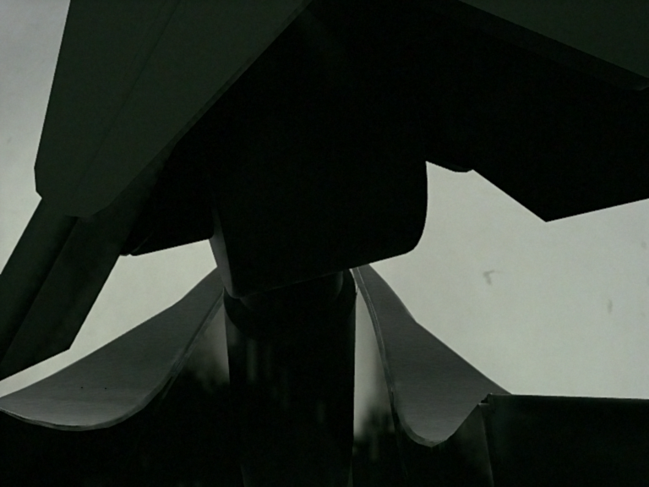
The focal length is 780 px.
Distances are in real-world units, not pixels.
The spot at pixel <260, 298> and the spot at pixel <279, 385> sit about 1.5 centimeters from each other.
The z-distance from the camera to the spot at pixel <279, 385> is 9.9 centimeters.
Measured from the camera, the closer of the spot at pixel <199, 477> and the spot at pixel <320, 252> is the spot at pixel <320, 252>.
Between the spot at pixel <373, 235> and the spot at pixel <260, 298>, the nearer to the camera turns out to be the spot at pixel <373, 235>.
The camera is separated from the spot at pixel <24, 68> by 38.0 centimeters.
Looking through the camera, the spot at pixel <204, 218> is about 7.0 centimeters away.
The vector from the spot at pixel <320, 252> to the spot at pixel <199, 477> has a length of 4.7 centimeters.
